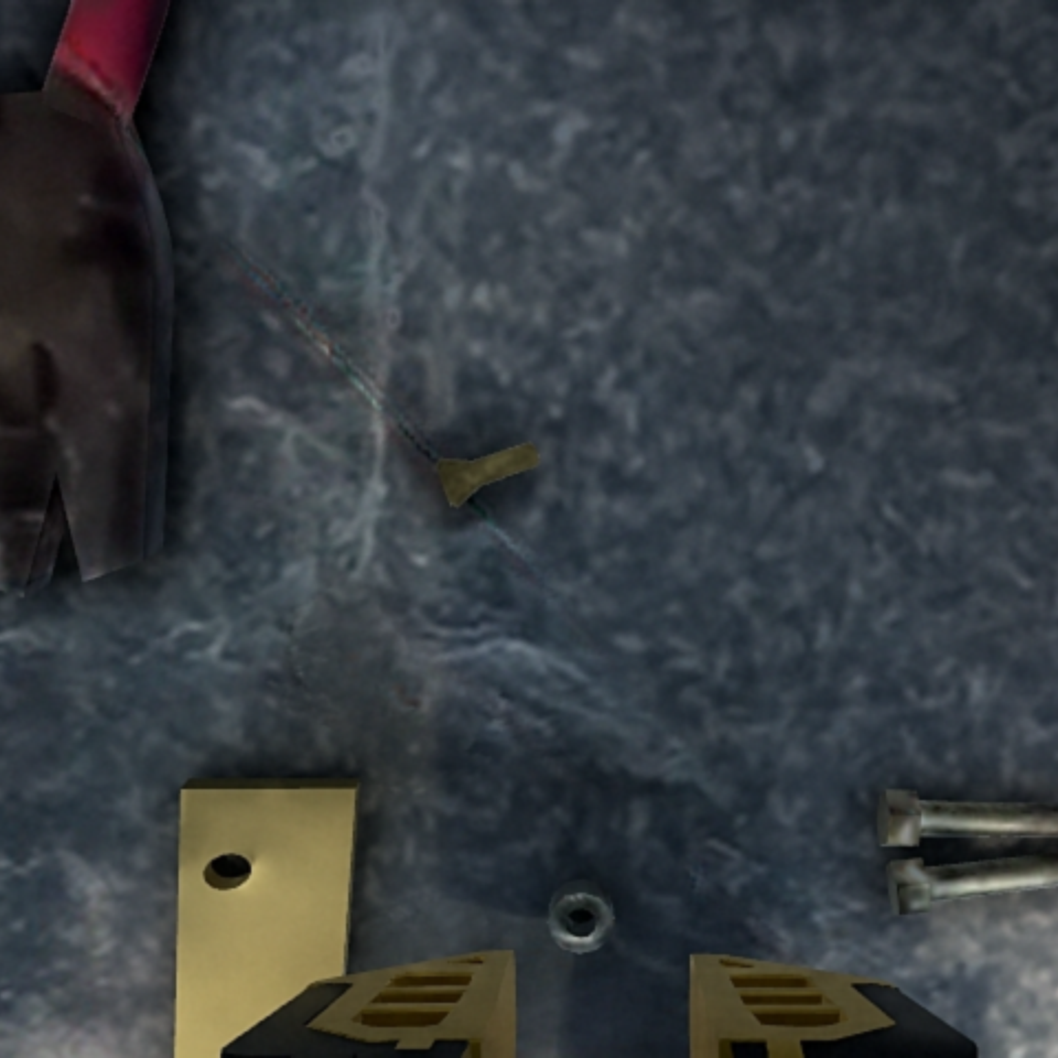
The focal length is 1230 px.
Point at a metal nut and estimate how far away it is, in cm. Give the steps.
Location: (565, 926)
Edge pixels: (581, 880), (581, 954)
Span in pixels = 954 - 880 = 74 px
Actual span ≈ 1.2 cm
Distance from the camera = focal length · actual span / span in pixels = 1230 · 1.2 / 74 = 19.9 cm
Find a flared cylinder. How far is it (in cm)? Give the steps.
Location: (523, 455)
Edge pixels: (443, 483), (535, 466)
Span in pixels = √((535 - 443)² + (483 - 466)²) = 94 px
Actual span ≈ 1.5 cm
Distance from the camera = focal length · actual span / span in pixels = 1230 · 1.5 / 94 = 19.6 cm
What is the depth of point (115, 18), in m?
0.167
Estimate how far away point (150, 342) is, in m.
0.177
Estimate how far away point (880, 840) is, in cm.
20.0
